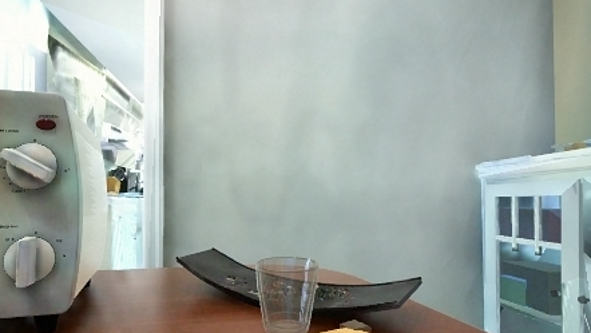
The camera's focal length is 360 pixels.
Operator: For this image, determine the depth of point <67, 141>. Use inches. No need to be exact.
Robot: approx. 11 in
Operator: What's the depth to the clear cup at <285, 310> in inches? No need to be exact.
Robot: approx. 11 in
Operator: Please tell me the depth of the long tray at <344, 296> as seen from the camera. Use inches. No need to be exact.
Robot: approx. 15 in
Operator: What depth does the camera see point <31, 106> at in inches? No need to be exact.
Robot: approx. 11 in
